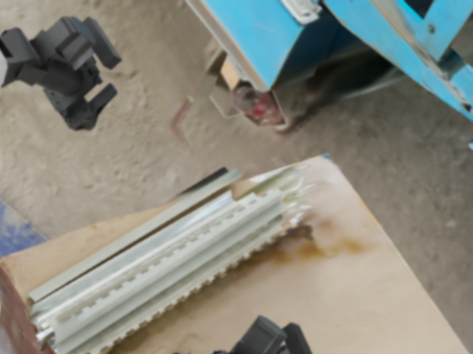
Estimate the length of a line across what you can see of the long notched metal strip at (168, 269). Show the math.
Physical span ≈ 4.8 cm
Edge pixels: (162, 259), (176, 281)
Span in the image = √((176 − 162)² + (281 − 259)²) = 26 px
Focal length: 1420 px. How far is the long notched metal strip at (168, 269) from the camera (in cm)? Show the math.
Distance from the camera = focal length × physical span ÷ span in the image = 1420 × 4.8 ÷ 26 = 262.2 cm
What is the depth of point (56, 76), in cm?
226.9
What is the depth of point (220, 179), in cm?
270.1
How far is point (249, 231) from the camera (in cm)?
262.8
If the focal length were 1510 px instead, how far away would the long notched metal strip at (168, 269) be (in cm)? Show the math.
Distance from the camera = focal length × physical span ÷ span in the image = 1510 × 4.8 ÷ 26 = 278.8 cm
